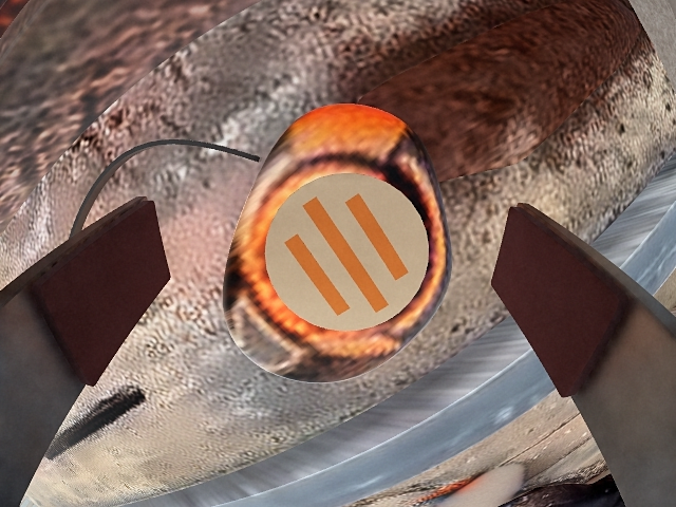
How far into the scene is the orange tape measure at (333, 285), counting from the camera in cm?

8.2 cm

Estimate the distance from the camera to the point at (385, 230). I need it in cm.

7.8 cm

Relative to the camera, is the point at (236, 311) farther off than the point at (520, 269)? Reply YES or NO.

YES

